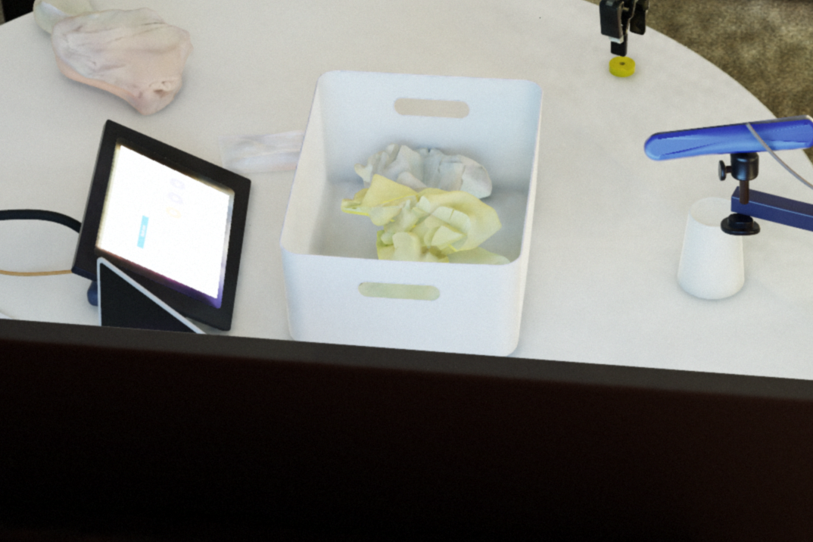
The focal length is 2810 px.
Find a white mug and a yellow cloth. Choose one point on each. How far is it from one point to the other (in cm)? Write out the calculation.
White mug: pixel (720, 256), depth ~ 343.8 cm
Yellow cloth: pixel (444, 209), depth ~ 343.3 cm
Difference across the image ~ 34.3 cm
Depth difference = 343.8 - 343.3 = 0.5 cm
Distance = sqrt(difference across the image**2 + depth difference**2) = sqrt(34.3**2 + 0.5**2) = 34.3 cm
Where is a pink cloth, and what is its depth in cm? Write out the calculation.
Position in the image: (113, 63)
Edges: (62, 19), (181, 79)
Apparent span = sqrt((181 - 62)**2 + (79 - 19)**2) = 133 px
True span ~ 19.2 cm
Depth = focal length * true span / apparent span = 2810 * 19.2 / 133 = 405.7 cm
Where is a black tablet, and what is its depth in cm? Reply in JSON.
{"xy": [197, 201], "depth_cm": 359.0}
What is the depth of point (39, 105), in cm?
384.1
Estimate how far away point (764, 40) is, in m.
5.206
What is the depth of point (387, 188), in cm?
351.5
